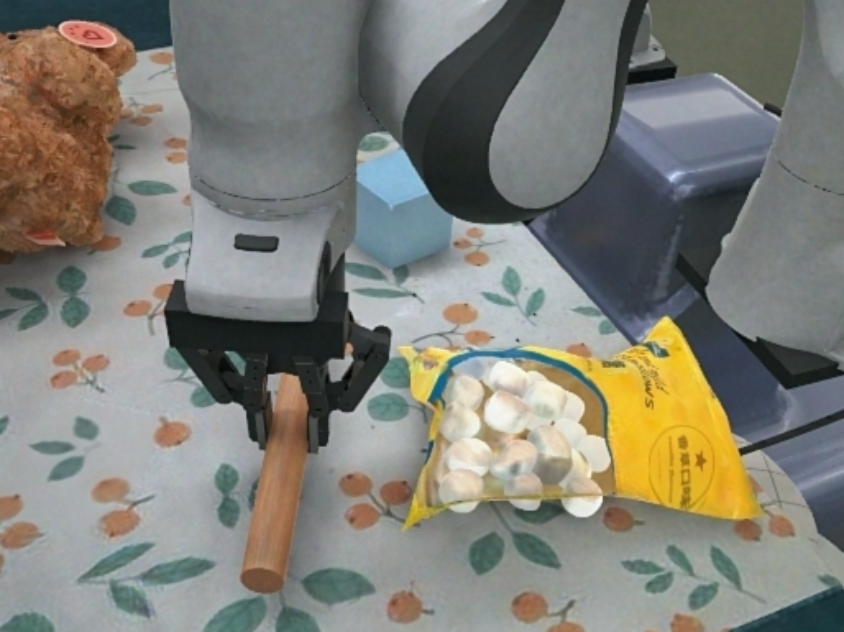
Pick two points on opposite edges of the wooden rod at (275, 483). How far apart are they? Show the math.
Real size ~ 2.6 cm
Opposite edges: (259, 480), (300, 488)
Size in pixels = sqrt((300 - 259)**2 + (488 - 480)**2) = 42 px
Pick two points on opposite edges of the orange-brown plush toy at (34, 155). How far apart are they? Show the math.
Real size ~ 18.1 cm
Opposite edges: (34, 29), (34, 251)
Size in pixels = 251 - 29 = 222 px
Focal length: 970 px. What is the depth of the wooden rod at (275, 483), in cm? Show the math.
Distance from the camera = focal length * real size / size in pixels = 970 * 2.6 / 42 = 60.0 cm
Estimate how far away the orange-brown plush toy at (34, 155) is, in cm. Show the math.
Distance from the camera = focal length * real size / size in pixels = 970 * 18.1 / 222 = 79.1 cm
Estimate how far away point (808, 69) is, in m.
0.691
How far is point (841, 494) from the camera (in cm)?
117.2
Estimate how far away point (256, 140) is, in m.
0.462
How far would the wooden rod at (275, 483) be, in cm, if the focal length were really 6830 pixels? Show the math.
Distance from the camera = focal length * real size / size in pixels = 6830 * 2.6 / 42 = 422.8 cm
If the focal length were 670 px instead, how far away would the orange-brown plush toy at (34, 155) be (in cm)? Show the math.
Distance from the camera = focal length * real size / size in pixels = 670 * 18.1 / 222 = 54.6 cm
